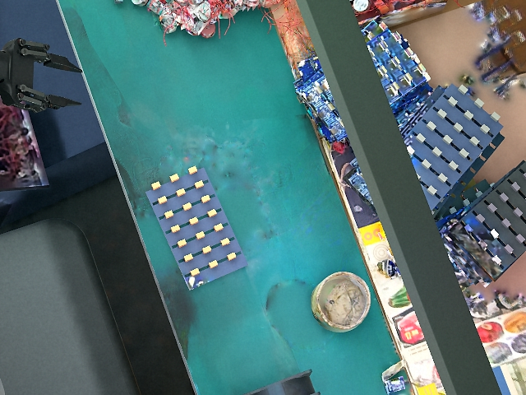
- How wide should I open the fingers to get around the round container, in cm? Just the number.
= 9
- Give your best guess for how wide the blue board panel near [196, 225] is. Give it in cm. Just the number.
= 10
- What's the camera depth reading for the blue board panel near [196, 225], in cm? Just the number.
= 276
- From the camera, how far is the round container, in cm? Just the number.
= 274
